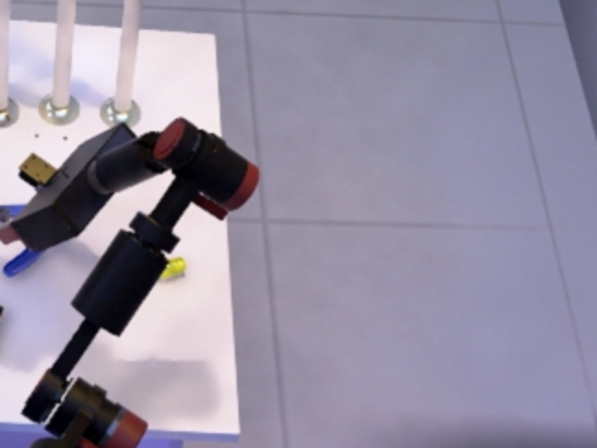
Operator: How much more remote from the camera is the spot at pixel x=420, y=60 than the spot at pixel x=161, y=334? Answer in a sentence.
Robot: The depth offset of the spot at pixel x=420, y=60 relative to the spot at pixel x=161, y=334 is 181 cm.
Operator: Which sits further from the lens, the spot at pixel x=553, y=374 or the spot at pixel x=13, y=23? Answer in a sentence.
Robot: Comparing the spot at pixel x=553, y=374 and the spot at pixel x=13, y=23, the more distant object is the spot at pixel x=553, y=374.
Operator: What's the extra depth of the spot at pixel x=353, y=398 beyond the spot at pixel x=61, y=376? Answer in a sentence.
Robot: How much farther the spot at pixel x=353, y=398 is than the spot at pixel x=61, y=376 from the camera: 146 cm.
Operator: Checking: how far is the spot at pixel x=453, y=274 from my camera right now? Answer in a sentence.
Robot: Measured from the camera, the spot at pixel x=453, y=274 is 324 cm away.
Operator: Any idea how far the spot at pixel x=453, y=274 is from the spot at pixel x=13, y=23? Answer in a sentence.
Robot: The distance separating the spot at pixel x=453, y=274 and the spot at pixel x=13, y=23 is roughly 141 cm.
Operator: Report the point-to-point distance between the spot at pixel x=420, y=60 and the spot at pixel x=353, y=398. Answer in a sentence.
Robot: The estimated distance from the spot at pixel x=353, y=398 to the spot at pixel x=420, y=60 is 92 cm.
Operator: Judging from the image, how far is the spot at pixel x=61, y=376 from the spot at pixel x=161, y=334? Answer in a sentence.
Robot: The segment joining the spot at pixel x=61, y=376 and the spot at pixel x=161, y=334 has a length of 25 cm.
